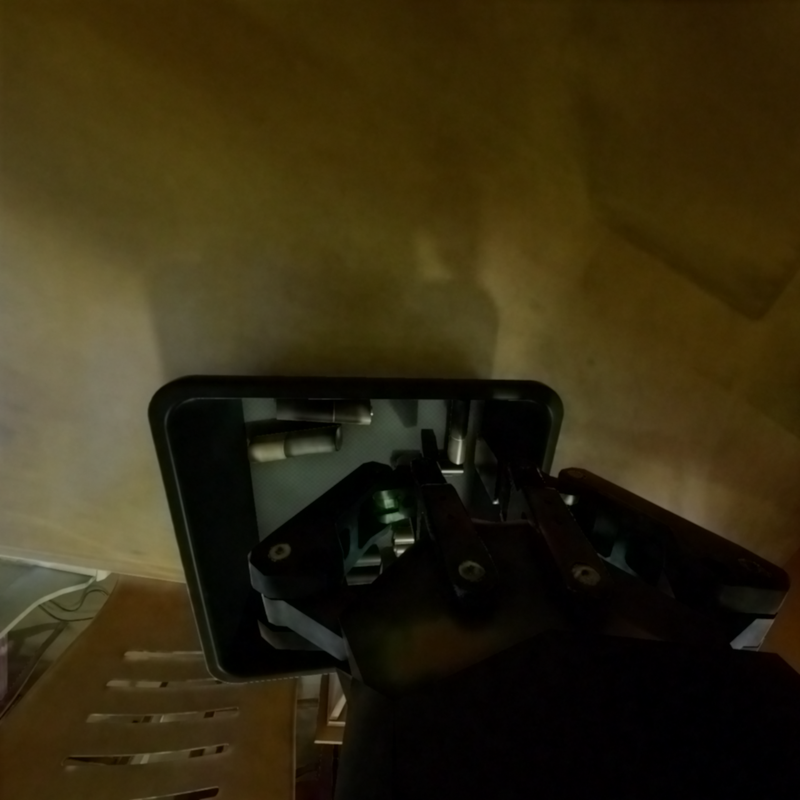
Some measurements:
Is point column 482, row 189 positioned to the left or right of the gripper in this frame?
Right.
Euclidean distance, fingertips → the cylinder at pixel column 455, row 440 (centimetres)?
1.1 centimeters.
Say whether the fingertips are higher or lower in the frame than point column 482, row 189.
Lower.
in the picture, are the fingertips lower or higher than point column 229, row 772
Higher.
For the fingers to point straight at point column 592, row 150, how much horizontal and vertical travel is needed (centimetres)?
Right by 6.5 centimeters, up by 14.9 centimeters.
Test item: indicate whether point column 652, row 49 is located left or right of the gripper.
Right.
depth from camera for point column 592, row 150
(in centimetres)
15.0 centimeters.
